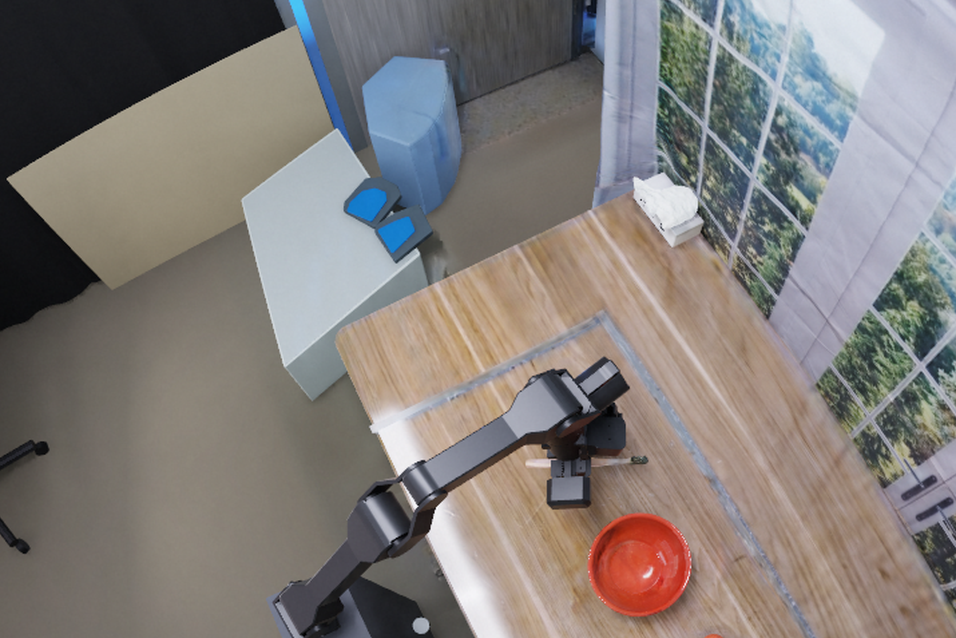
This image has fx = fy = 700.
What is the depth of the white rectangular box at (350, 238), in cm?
217.4
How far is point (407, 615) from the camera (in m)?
1.555
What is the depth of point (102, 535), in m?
2.082
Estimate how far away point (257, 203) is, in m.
2.267
